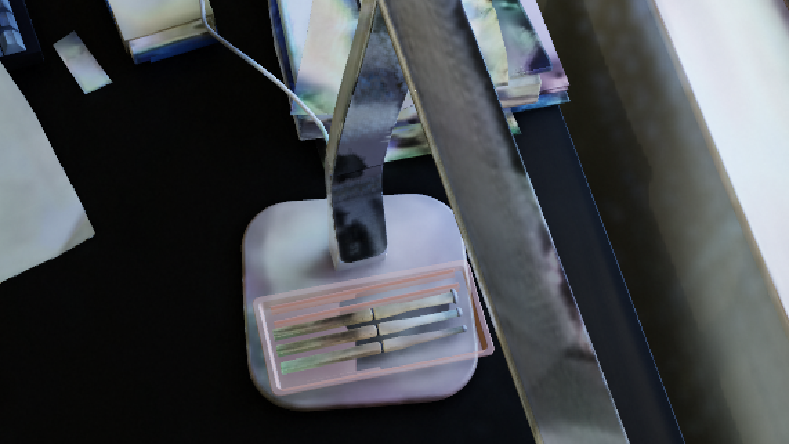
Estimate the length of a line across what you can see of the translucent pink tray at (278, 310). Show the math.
True span ≈ 17.4 cm
Edge pixels: (261, 348), (480, 305)
Apparent span = sqrt((480 - 261)^2 + (348 - 305)^2) = 223 px
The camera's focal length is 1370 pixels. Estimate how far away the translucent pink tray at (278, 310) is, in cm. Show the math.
Depth = focal length * true span / apparent span = 1370 * 17.4 / 223 = 106.9 cm
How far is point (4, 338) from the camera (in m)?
1.050
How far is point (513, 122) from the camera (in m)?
1.189
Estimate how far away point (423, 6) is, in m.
0.747
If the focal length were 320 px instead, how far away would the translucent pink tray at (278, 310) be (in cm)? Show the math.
Depth = focal length * true span / apparent span = 320 * 17.4 / 223 = 25.0 cm
